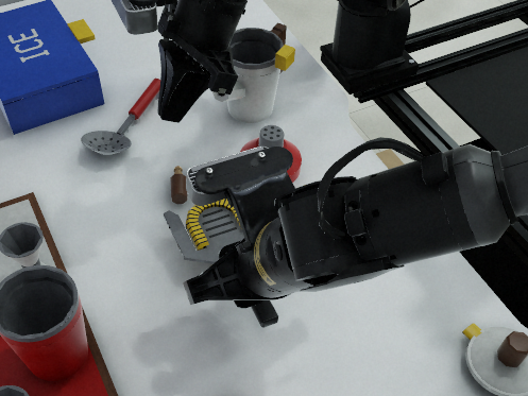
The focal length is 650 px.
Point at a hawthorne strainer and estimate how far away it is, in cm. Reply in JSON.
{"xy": [210, 222], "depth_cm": 65.5}
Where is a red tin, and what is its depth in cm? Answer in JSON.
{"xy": [37, 338], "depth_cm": 50.7}
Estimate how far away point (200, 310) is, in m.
0.636
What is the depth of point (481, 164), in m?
0.341
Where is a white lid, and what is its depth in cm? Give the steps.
Location: (503, 367)
Opposite edges: (501, 395), (513, 329)
Apparent size = sqrt((513 - 501)**2 + (395 - 329)**2) = 67 px
Physical size ~ 6.0 cm
Depth = focal length * physical size / apparent size = 650 * 6.0 / 67 = 58.2 cm
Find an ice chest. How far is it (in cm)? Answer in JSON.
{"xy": [7, 52], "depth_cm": 79.4}
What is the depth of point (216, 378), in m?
0.593
